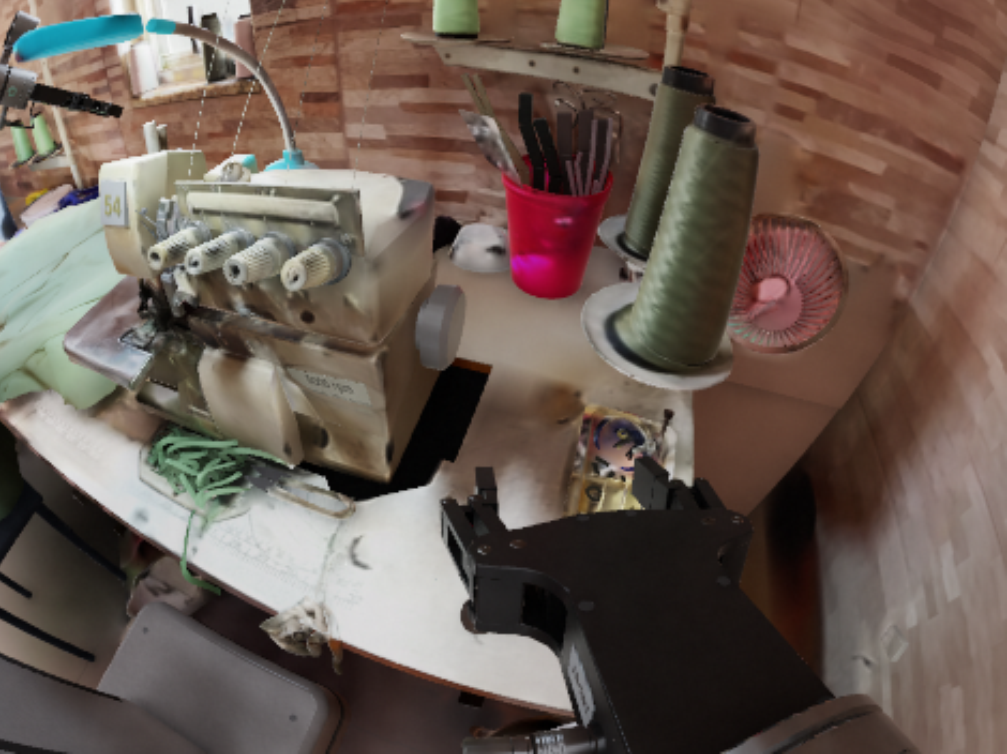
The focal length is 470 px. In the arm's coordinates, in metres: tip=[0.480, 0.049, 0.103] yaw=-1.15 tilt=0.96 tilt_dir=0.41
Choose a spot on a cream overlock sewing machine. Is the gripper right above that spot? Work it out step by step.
Cream overlock sewing machine: pixel (326, 360)
Where the gripper would land: (522, 591)
Error right in the picture ≈ -0.125 m
Error up in the picture ≈ 0.115 m
Picture right, in the arm's axes = (cos(yaw), sin(yaw)) = (cos(-1.15), sin(-1.15)) = (0.408, -0.913)
Picture up, in the arm's axes = (-sin(yaw), cos(yaw)) = (0.913, 0.408)
Move = error right × picture right + error up × picture up = -0.125 × (0.408, -0.913) + 0.115 × (0.913, 0.408) = (0.054, 0.161) m
Goal = tip + move = (0.480, 0.049) + (0.054, 0.161) = (0.534, 0.210) m
Distance to move = √(0.054² + 0.161²) = 0.170 m
Lined up (within 0.02 m)? 0.170 ≥ 0.02, so no
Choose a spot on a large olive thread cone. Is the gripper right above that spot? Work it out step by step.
Large olive thread cone: pixel (675, 281)
Where the gripper would land: (522, 591)
Error right in the picture ≈ 0.099 m
Error up in the picture ≈ 0.132 m
Picture right, in the arm's axes = (cos(yaw), sin(yaw)) = (cos(-1.15), sin(-1.15)) = (0.408, -0.913)
Picture up, in the arm's axes = (-sin(yaw), cos(yaw)) = (0.913, 0.408)
Move = error right × picture right + error up × picture up = 0.099 × (0.408, -0.913) + 0.132 × (0.913, 0.408) = (0.161, -0.037) m
Goal = tip + move = (0.480, 0.049) + (0.161, -0.037) = (0.641, 0.012) m
Distance to move = √(0.161² + (-0.037)²) = 0.165 m
Lined up (within 0.02 m)? 0.165 ≥ 0.02, so no
